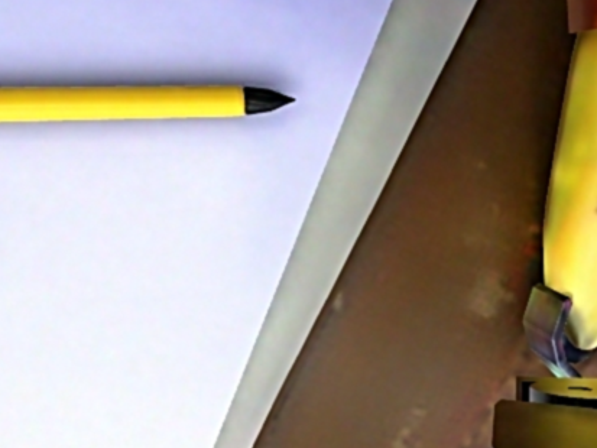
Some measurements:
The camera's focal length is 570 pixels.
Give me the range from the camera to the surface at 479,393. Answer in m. I'd say 0.229 m.
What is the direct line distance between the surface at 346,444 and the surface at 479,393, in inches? 2.4 in or so.
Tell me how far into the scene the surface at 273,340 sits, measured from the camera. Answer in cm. It's 20.2 cm away.
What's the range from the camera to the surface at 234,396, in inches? Roughly 8.0 in from the viewpoint.
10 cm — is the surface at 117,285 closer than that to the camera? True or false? false
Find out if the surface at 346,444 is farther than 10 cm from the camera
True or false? true
